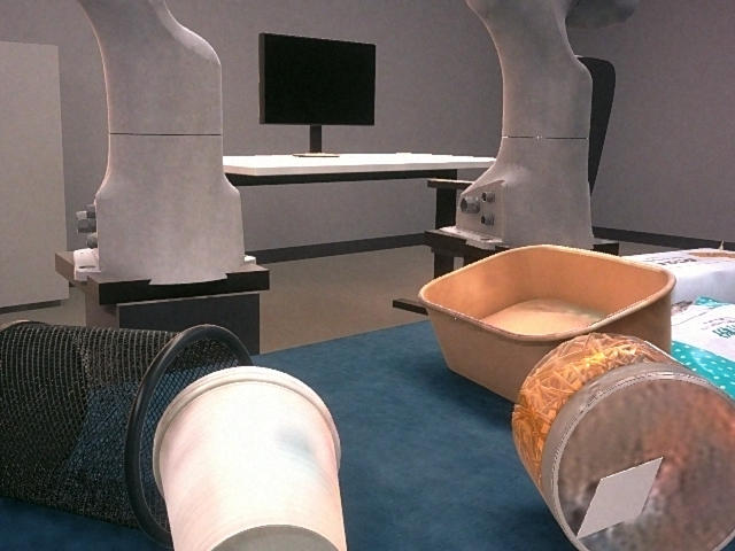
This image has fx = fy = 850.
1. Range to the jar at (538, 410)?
The jar at (538, 410) sits about 344 mm away.
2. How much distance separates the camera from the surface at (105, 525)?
It's roughly 357 mm from the lens.
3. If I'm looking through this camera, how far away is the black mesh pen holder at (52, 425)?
Its depth is about 396 mm.
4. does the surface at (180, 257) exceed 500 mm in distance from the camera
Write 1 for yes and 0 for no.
1
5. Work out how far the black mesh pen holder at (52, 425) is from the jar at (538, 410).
Somewhere around 223 mm.
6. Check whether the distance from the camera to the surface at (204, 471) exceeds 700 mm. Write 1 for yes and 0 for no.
0
